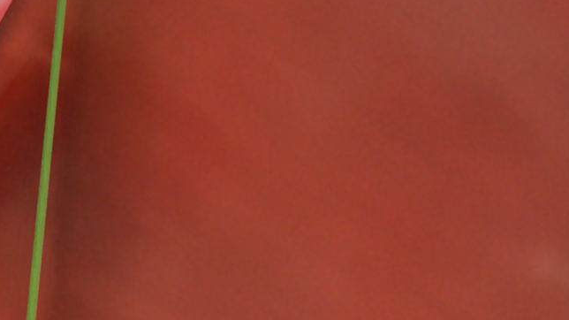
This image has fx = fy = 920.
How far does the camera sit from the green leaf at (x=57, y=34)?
5 inches

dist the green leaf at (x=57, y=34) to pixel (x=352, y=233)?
2 inches

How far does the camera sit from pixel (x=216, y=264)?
6 inches

